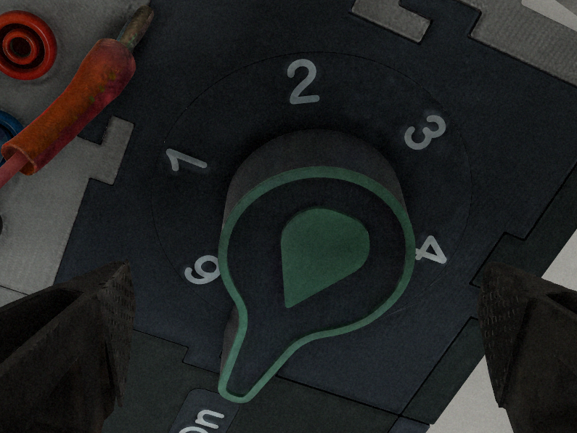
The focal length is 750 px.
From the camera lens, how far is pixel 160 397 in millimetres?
203

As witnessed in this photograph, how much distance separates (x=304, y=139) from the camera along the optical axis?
159mm

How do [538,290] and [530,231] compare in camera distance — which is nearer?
[538,290]

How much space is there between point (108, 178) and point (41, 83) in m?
0.025

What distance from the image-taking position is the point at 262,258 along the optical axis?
0.158 meters

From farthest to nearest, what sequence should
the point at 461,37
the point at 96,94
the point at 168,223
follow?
the point at 168,223
the point at 461,37
the point at 96,94

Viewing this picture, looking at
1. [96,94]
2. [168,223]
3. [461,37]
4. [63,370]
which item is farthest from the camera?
[168,223]

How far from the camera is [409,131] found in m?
0.166

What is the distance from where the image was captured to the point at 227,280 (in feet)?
0.521

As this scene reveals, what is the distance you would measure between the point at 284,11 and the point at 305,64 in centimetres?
1.2

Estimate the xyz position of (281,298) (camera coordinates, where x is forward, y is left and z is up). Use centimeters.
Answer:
(16.3, 0.1, -1.8)

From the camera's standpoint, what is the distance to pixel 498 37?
0.156 m

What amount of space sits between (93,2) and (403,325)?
0.351ft

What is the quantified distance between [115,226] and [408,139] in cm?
7.1

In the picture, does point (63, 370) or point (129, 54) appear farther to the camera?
point (129, 54)

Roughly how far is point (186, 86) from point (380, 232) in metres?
0.052

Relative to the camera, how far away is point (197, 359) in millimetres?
196

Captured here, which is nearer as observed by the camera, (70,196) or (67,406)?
(67,406)

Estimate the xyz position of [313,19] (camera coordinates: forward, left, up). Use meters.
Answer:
(0.153, -0.005, 0.040)

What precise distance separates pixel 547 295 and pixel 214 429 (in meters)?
0.114

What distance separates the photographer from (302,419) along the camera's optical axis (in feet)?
0.682

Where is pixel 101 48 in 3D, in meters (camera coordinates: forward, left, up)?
(0.139, 0.035, 0.031)

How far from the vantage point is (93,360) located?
12.5cm
